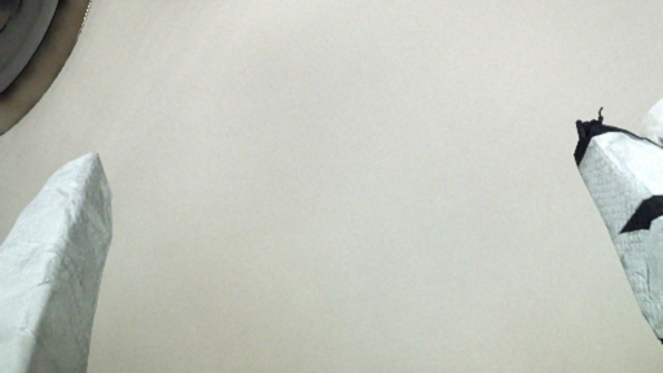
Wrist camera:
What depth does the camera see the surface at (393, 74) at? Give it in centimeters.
roughly 36.1 centimeters
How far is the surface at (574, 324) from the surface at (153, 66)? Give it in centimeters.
roughly 34.1 centimeters
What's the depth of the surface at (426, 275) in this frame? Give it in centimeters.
roughly 32.6 centimeters
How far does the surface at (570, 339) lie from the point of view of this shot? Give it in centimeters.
roughly 29.0 centimeters
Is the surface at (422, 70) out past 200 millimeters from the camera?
yes
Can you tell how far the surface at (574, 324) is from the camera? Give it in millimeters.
roughly 291 millimeters
